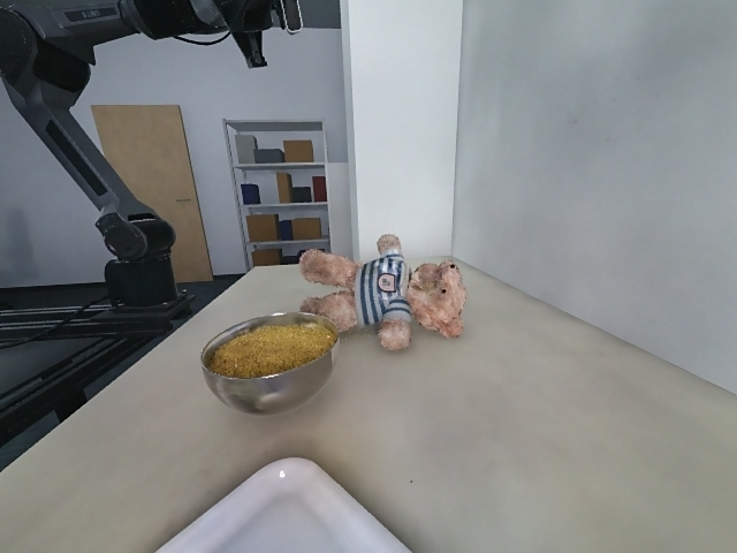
> Next: the spot at pixel (600, 495) or the teddy bear near (385, 283), which is closer to the camera?
The spot at pixel (600, 495)
> Of the spot at pixel (629, 20) and the spot at pixel (532, 198), which one is farther from the camera?
The spot at pixel (532, 198)
> Length of the straight line joining the teddy bear near (385, 283) and the spot at pixel (532, 198)?
About 37.5 cm
> i need the depth for the spot at pixel (387, 125)
About 87.8 cm
> I'd like to know which is nearer the camera: the spot at pixel (631, 229) or the spot at pixel (206, 323).
The spot at pixel (631, 229)
> How far away from the viewer does the spot at pixel (192, 358) sit?
About 39.3 cm
